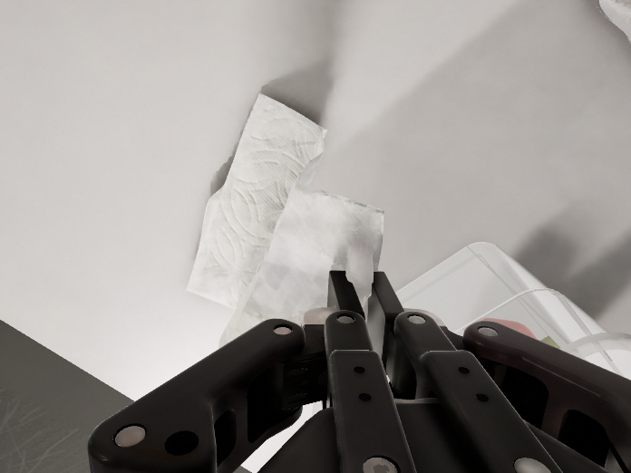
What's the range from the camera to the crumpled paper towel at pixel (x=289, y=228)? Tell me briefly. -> 0.160 m or so.
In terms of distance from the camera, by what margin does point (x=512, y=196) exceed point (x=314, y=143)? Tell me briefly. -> I'd say 0.042 m.
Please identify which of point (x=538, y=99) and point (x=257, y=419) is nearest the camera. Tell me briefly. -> Point (x=257, y=419) is in front.
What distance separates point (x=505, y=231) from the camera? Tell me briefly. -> 0.296 m from the camera.
